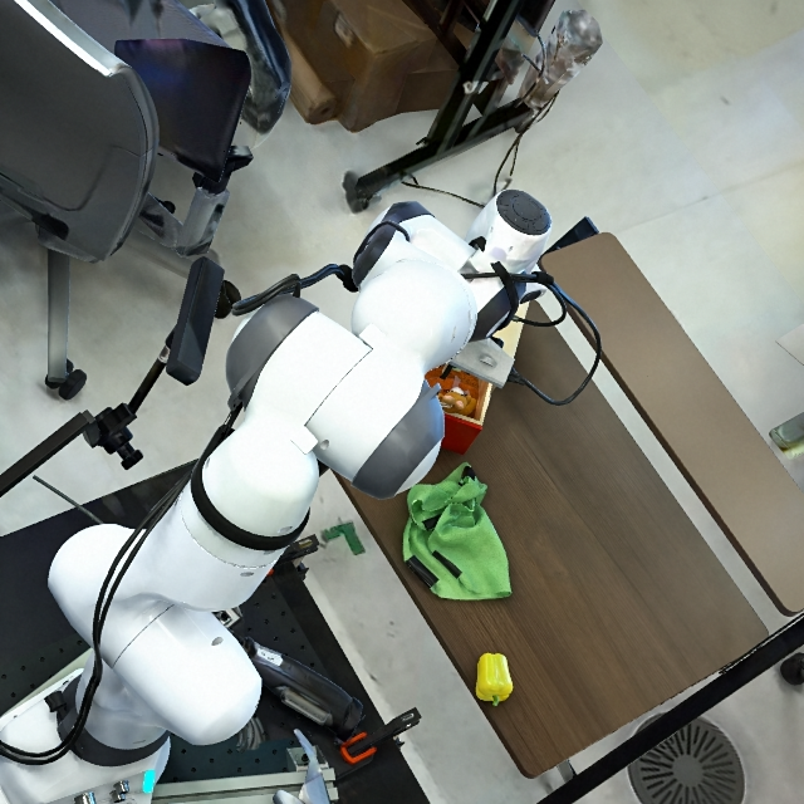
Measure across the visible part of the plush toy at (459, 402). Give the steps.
True size ≈ 4.8 cm
Edge pixels: (446, 389), (470, 413)
Size in pixels = √((470 − 446)² + (413 − 389)²) = 34 px
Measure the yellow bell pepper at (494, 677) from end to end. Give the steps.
True size ≈ 6.8 cm
Edge pixels: (494, 654), (494, 705)
Size in pixels = 705 − 654 = 51 px
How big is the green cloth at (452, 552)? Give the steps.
True size ≈ 16.6 cm
Edge pixels: (434, 485), (466, 600)
Size in pixels = √((466 − 434)² + (600 − 485)²) = 119 px
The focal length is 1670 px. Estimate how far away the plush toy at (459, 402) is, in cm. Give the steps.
Depth = focal length × true size / size in pixels = 1670 × 4.8 / 34 = 235.8 cm
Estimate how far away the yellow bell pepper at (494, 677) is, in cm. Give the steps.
Depth = focal length × true size / size in pixels = 1670 × 6.8 / 51 = 222.7 cm
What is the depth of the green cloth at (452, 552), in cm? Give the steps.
Depth = focal length × true size / size in pixels = 1670 × 16.6 / 119 = 233.0 cm
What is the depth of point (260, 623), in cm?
212.1
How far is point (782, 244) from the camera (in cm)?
377.2
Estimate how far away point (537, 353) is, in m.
2.528
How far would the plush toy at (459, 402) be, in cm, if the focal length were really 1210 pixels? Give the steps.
Depth = focal length × true size / size in pixels = 1210 × 4.8 / 34 = 170.8 cm
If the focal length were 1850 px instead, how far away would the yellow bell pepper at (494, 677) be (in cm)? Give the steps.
Depth = focal length × true size / size in pixels = 1850 × 6.8 / 51 = 246.7 cm
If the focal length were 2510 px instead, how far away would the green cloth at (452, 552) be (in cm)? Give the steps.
Depth = focal length × true size / size in pixels = 2510 × 16.6 / 119 = 350.1 cm
